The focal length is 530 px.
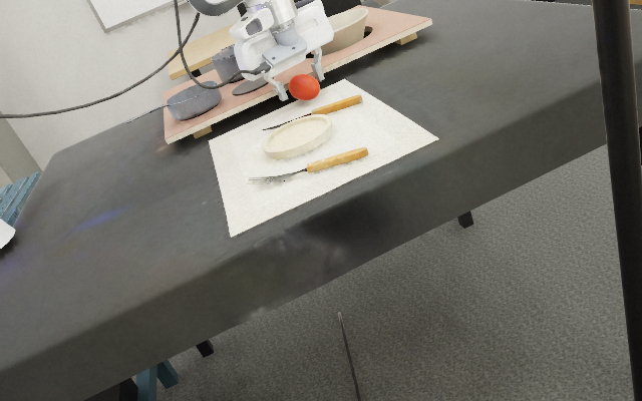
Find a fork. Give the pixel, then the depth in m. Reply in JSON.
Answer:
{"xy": [340, 159], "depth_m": 0.758}

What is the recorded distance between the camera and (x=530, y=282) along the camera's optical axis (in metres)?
1.573

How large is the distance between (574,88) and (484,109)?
11.9 cm

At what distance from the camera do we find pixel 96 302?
26.92 inches

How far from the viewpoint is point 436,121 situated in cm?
77.7

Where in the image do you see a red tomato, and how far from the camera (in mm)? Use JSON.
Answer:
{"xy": [298, 83], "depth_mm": 1037}

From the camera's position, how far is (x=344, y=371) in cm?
153.7

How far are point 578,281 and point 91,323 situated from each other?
4.396 feet

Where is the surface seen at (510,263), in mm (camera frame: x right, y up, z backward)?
(600, -199, -1671)

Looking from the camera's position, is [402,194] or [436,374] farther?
[436,374]

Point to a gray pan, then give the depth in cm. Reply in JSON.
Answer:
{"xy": [183, 104], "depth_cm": 109.4}

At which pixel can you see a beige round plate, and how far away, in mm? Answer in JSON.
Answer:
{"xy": [285, 146], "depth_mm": 875}

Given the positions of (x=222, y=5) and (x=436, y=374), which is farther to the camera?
(x=436, y=374)

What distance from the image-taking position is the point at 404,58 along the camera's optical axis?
1086mm

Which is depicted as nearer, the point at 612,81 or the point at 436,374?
the point at 612,81

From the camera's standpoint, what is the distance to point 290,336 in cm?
174.8

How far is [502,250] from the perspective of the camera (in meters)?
1.735

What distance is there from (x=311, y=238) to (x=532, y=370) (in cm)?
92.6

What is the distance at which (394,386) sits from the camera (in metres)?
1.429

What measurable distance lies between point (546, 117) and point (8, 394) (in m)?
0.767

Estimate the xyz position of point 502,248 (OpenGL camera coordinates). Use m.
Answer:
(0.599, -0.158, -1.743)
